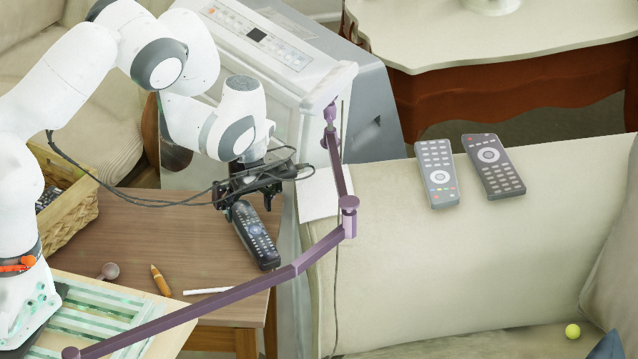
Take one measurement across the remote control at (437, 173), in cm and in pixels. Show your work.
True size: about 7.0 cm
Edge pixels: (422, 176), (455, 170)
Apparent size = sqrt((455 - 422)^2 + (176 - 170)^2) = 34 px
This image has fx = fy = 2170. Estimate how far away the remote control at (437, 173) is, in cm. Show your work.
Depth = focal length * true size / apparent size = 2170 * 7.0 / 34 = 446.8 cm
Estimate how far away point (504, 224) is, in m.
4.404
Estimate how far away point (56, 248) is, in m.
4.503
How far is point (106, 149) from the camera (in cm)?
490.4
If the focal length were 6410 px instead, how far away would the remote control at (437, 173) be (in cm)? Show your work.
Depth = focal length * true size / apparent size = 6410 * 7.0 / 34 = 1319.7 cm
